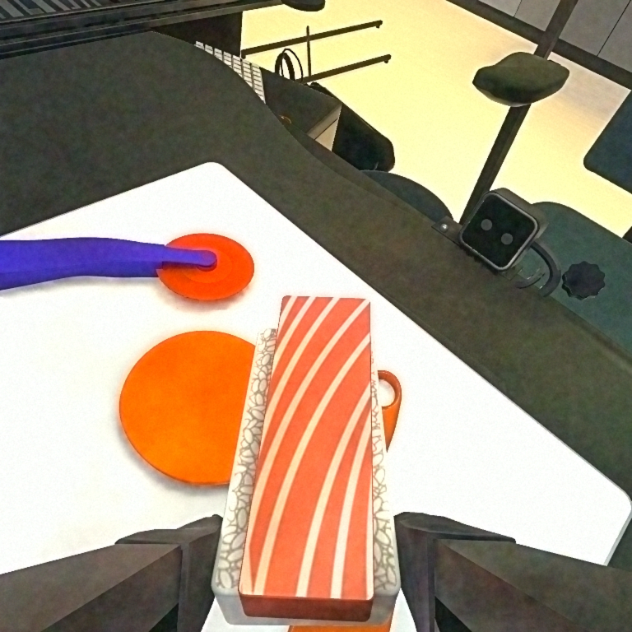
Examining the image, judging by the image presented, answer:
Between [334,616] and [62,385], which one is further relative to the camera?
[62,385]

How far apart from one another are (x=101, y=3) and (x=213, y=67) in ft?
0.577

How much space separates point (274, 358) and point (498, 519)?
0.180m

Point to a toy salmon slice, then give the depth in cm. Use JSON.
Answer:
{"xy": [304, 553], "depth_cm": 8.6}

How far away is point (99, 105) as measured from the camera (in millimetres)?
413

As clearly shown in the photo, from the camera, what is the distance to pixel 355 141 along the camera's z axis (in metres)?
1.601

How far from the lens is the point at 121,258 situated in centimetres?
28.1

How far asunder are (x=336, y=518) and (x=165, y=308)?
8.58 inches

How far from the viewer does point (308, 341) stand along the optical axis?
124 mm

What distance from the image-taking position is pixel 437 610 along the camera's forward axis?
0.085 m

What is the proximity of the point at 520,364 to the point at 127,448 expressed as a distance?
0.239 meters

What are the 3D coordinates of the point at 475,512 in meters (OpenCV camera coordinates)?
(0.079, 0.097, 0.239)

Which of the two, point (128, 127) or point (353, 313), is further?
point (128, 127)

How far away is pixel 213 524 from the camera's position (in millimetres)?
101

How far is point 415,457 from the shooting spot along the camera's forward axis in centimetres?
25.2

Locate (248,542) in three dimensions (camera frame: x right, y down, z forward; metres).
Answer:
(-0.012, 0.041, 0.087)

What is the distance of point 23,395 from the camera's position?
0.235 metres

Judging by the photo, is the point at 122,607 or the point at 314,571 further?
the point at 314,571

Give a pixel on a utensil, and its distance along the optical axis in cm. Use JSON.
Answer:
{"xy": [230, 272], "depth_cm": 30.0}
